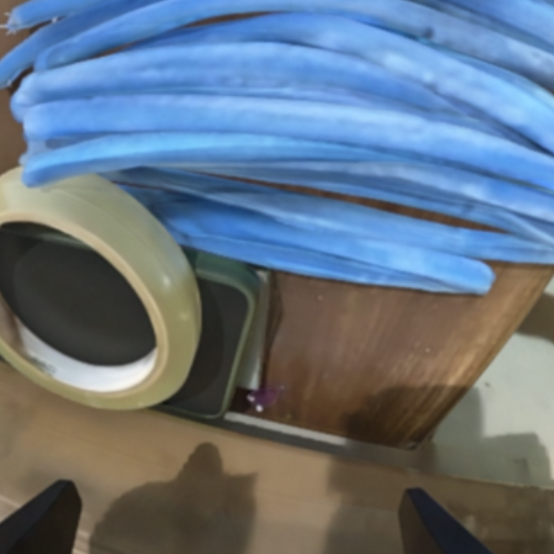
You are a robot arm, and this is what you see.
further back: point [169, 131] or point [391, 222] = point [391, 222]
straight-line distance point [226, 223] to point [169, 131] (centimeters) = 3.4
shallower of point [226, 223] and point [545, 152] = point [545, 152]
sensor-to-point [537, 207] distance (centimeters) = 8.7
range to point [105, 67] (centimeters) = 7.3
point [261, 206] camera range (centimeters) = 10.6
